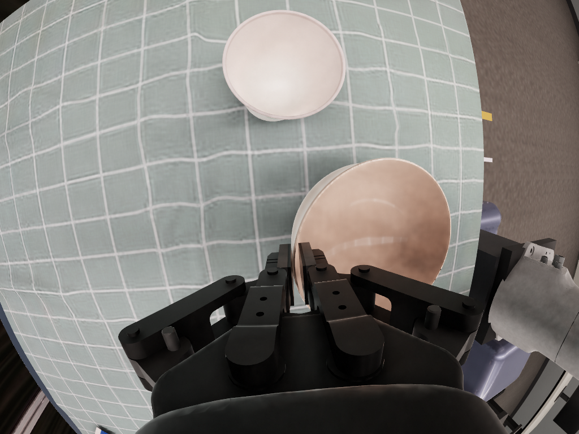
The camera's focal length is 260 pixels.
Q1. Tell me how much more distant the point at <445, 69> is than the point at <430, 206>.
A1. ~5.5 centimetres

Q2. If I'm looking through this camera, how far away is the point at <408, 202>?
A2. ~18.4 centimetres

Q3. How far off is the point at <160, 357> from whoever took this picture?
A3. ~6.8 centimetres

Q4. Let me know the depth of the point at <409, 383>.
A4. ~4.7 centimetres

Q5. How far away from the viewer does the point at <251, 79> sit?
A5. ~18.7 centimetres

Q6. depth from camera for the point at <225, 321>
A6. ~10.9 centimetres

Q7. What's the length of the vector from the point at <409, 383> to the point at <160, 357>?
A7. ~7.4 centimetres

